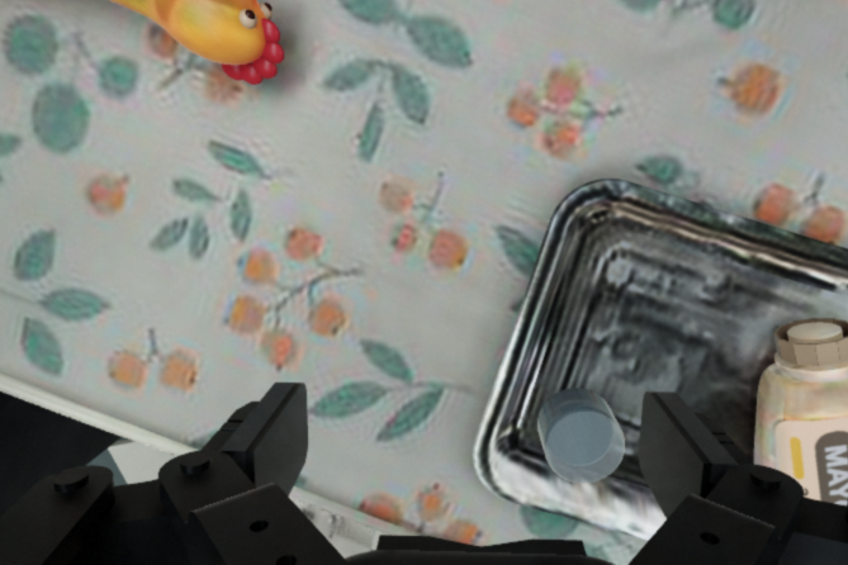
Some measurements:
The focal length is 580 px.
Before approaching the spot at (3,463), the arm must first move 320 mm left and 143 mm down.
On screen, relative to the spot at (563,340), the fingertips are lower.
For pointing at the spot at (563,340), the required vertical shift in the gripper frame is down.
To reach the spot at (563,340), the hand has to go right.
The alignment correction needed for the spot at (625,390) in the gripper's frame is 88 mm right and 65 mm down.
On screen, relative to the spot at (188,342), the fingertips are lower.
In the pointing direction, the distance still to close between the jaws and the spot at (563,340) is 166 mm.
